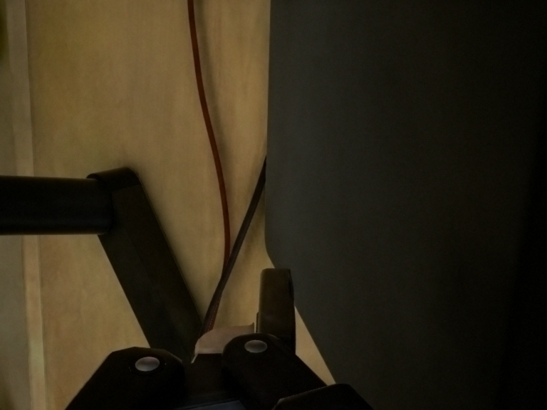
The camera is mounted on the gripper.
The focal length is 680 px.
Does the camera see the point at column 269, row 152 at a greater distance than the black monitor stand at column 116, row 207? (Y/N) N.
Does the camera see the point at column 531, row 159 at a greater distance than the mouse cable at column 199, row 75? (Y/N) N.
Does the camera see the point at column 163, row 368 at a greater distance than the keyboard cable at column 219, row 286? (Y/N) N.
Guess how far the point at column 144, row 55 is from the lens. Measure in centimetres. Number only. 47
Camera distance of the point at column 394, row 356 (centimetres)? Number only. 21
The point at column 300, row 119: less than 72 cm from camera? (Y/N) Y.
